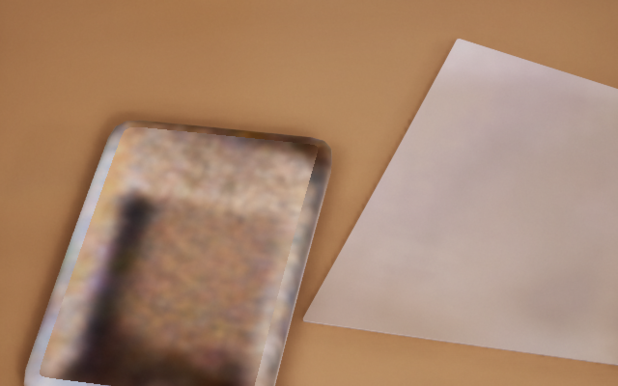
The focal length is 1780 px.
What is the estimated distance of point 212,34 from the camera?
1.583 ft

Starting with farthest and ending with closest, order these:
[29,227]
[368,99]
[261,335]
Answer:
[368,99]
[29,227]
[261,335]

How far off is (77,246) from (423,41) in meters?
0.117

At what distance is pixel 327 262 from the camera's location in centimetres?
44.0

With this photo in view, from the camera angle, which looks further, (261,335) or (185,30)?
(185,30)

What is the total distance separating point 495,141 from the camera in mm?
462

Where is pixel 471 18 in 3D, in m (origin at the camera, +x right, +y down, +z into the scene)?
(0.045, -0.048, 0.490)

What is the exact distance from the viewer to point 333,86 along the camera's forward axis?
474 mm

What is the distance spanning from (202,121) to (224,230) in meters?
0.043

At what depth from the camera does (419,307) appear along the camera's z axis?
1.413 ft

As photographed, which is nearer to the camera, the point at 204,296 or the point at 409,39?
the point at 204,296

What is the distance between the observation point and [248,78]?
1.555 feet

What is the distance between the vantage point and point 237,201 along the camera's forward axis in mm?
438

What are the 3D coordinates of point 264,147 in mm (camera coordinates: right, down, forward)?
(-11, -12, 448)

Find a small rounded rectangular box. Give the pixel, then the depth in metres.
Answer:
(184,265), 0.426 metres

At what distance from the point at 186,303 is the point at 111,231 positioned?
2.8cm

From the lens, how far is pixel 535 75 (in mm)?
476

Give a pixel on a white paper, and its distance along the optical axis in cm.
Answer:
(449, 211), 44.8 cm

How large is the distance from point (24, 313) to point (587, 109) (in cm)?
15.7
